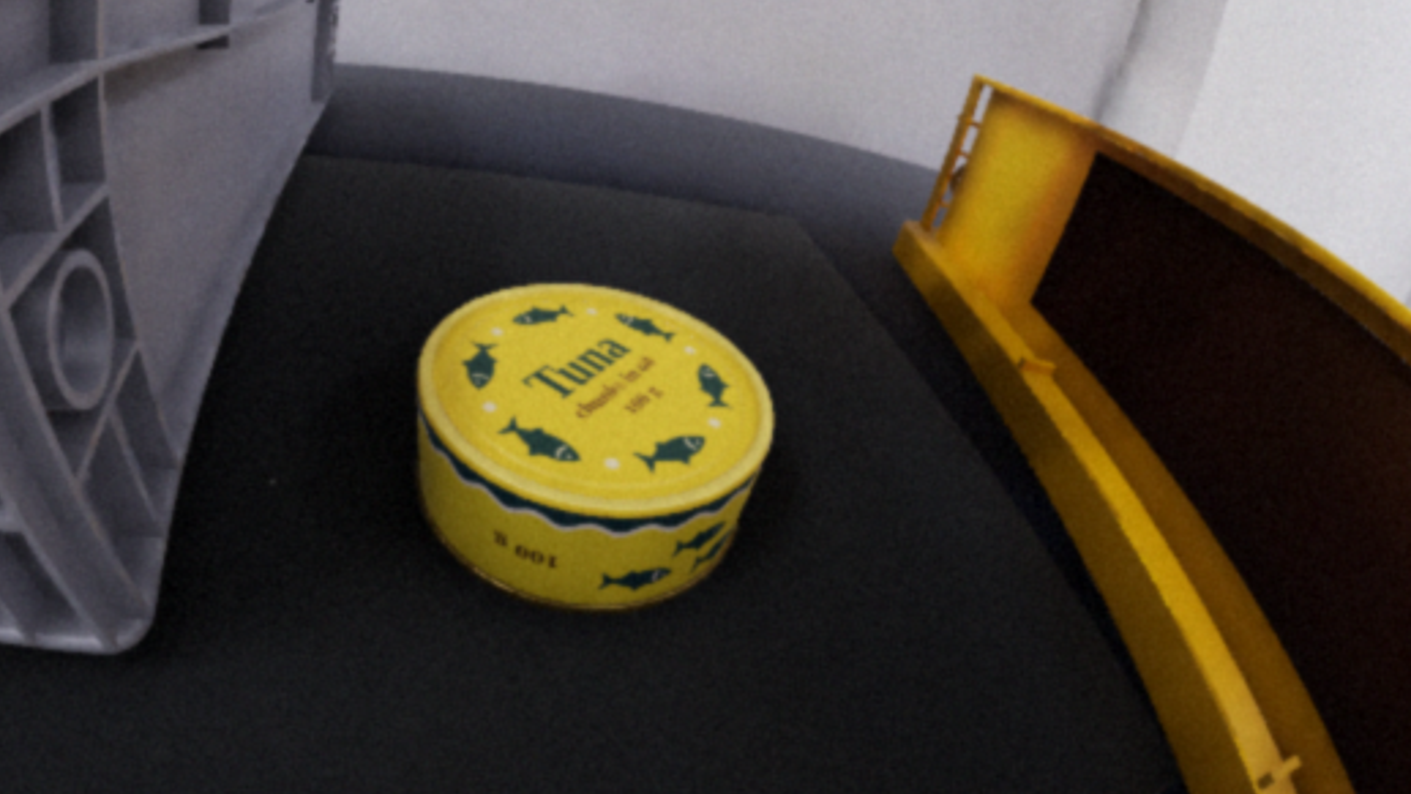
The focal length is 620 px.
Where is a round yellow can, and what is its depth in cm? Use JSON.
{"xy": [560, 503], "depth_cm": 9.1}
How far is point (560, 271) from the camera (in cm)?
21.9
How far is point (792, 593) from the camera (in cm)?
12.1
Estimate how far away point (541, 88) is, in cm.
50.0
